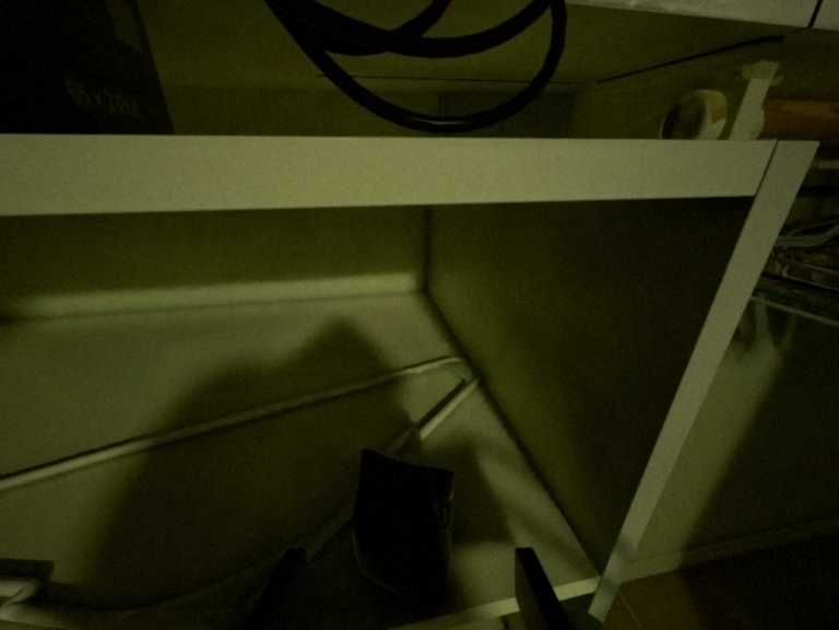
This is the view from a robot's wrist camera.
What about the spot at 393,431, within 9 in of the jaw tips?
Yes.

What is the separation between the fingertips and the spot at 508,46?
31.9 cm.

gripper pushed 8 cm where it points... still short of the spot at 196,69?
Yes.

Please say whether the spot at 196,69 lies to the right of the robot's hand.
No.

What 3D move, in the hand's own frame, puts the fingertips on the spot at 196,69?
Left 20.3 cm, up 33.4 cm and forward 15.2 cm.

